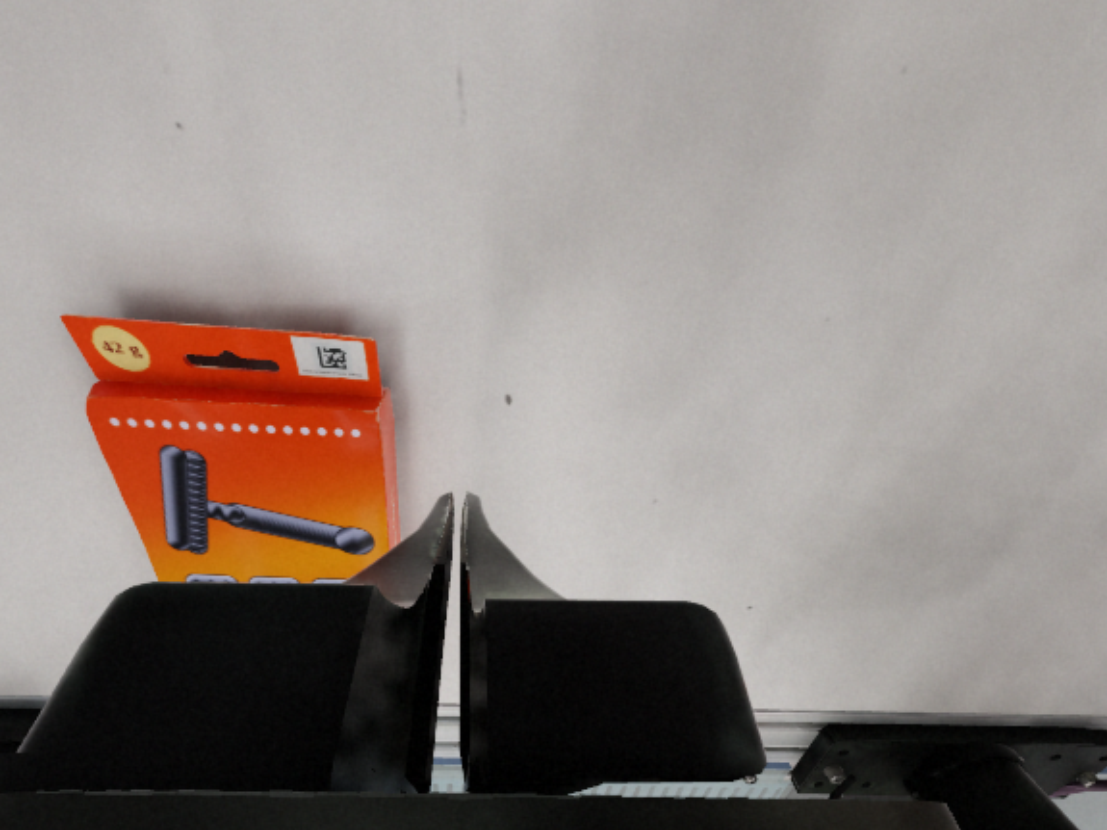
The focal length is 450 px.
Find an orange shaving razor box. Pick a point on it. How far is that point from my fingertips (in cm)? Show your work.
Where the fingertips would meet: at (453, 493), depth ≈ 14.4 cm
Orange shaving razor box: at (231, 495), depth ≈ 17.2 cm
Ahead = object depth - fingertip depth = 17.2 - 14.4 = 2.8 cm
Right of the fingertips ≈ -8.7 cm
Down from the fingertips ≈ 0.4 cm
Straight-line distance = sqrt(ahead^2 + right^2 + down^2) = sqrt(2.8^2 + (-8.7)^2 + 0.4^2) = 9.1 cm
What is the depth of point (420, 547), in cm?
9.9
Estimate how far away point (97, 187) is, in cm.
14.3
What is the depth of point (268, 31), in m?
0.125
